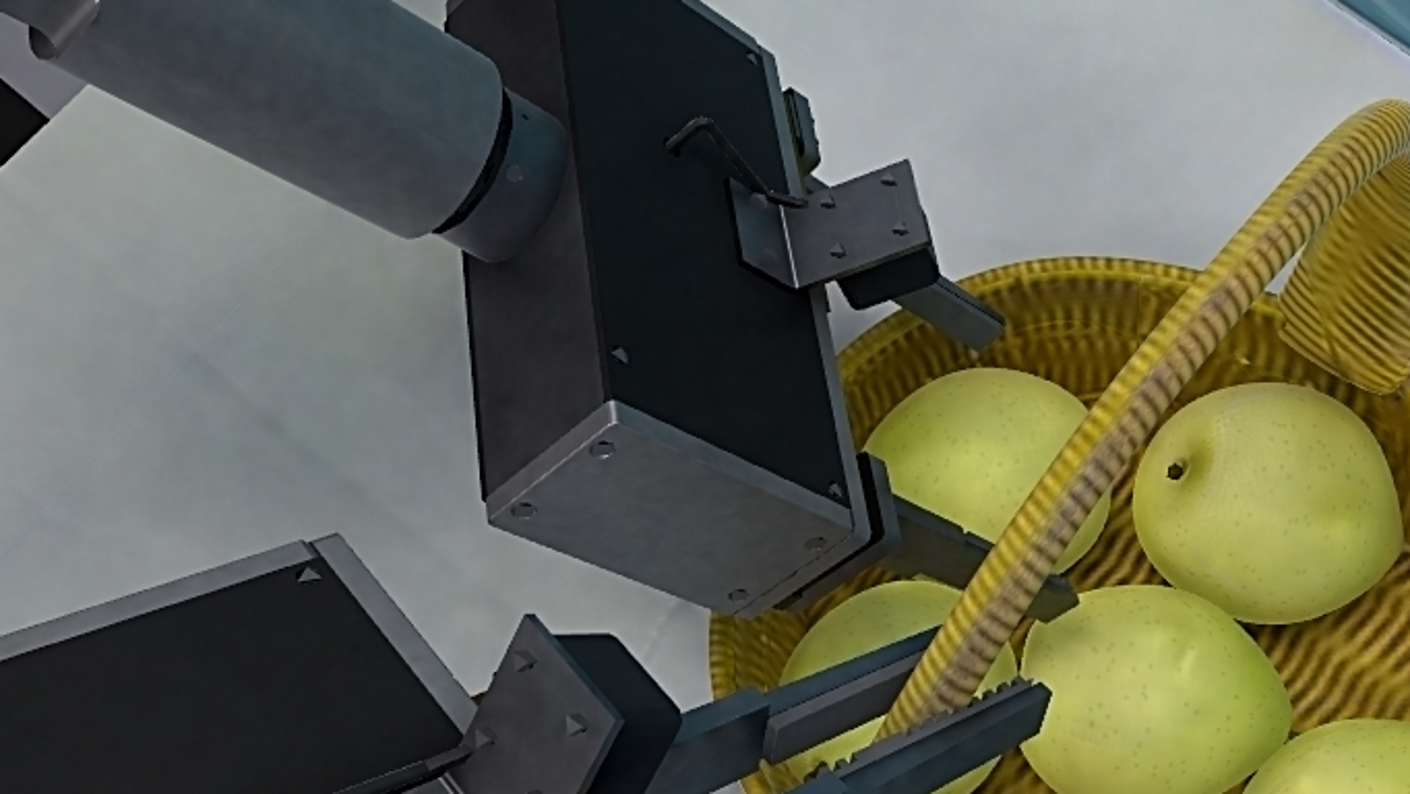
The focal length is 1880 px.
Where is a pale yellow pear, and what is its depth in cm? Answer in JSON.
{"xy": [1278, 499], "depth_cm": 56.5}
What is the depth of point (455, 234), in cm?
41.2
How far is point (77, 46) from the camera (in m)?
0.35
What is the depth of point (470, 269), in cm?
43.0
